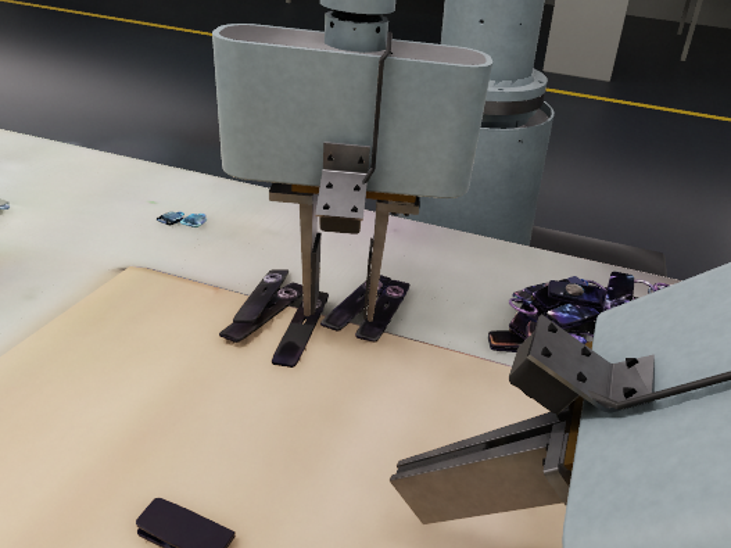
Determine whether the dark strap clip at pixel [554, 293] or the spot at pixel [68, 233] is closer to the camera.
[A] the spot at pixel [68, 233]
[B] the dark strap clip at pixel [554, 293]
[B] the dark strap clip at pixel [554, 293]
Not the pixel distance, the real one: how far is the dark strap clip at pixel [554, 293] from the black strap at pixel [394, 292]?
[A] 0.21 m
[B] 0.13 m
[B] 0.13 m
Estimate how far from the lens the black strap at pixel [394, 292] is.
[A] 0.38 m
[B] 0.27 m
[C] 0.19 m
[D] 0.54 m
[D] 0.54 m
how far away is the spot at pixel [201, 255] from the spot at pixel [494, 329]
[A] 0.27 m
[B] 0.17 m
[A] 0.27 m
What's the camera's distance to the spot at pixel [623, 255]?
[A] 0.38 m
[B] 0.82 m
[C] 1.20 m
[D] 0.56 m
[C] 1.20 m
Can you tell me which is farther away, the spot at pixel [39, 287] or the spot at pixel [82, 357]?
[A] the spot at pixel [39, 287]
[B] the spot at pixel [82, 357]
[A] the spot at pixel [39, 287]
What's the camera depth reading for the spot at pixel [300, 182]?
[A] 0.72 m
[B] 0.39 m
[B] 0.39 m
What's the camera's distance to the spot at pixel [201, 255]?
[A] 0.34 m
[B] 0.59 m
[B] 0.59 m
